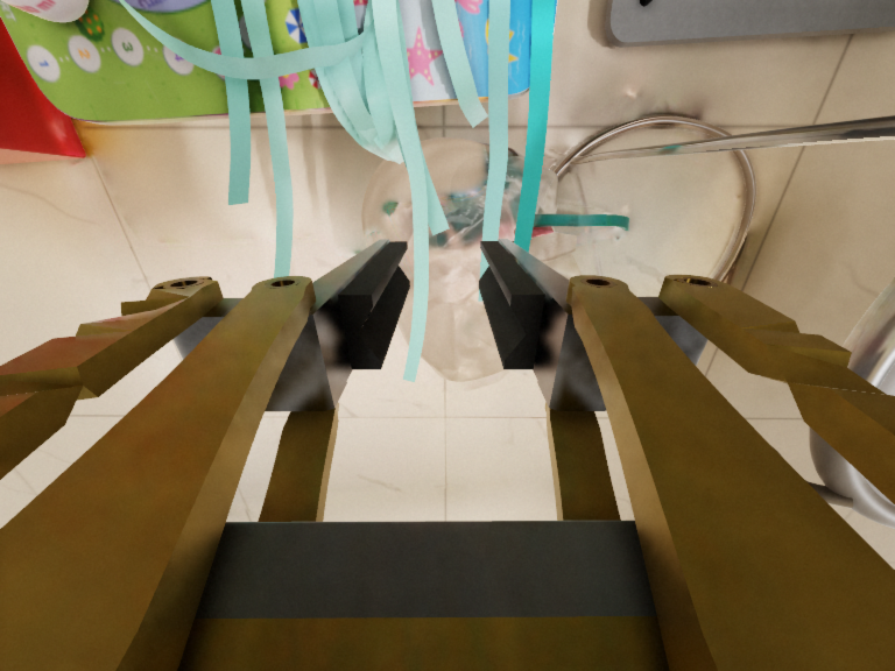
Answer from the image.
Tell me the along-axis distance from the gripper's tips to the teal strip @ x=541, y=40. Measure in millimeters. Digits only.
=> 162
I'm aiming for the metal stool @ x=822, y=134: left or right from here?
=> right
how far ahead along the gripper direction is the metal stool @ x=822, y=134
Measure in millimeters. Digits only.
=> 80
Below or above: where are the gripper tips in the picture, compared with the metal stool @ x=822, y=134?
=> below
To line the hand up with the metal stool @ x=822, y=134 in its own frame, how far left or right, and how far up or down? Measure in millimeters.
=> 224 to the right; 57 up
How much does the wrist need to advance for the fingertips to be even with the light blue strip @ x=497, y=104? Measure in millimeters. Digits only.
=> 160
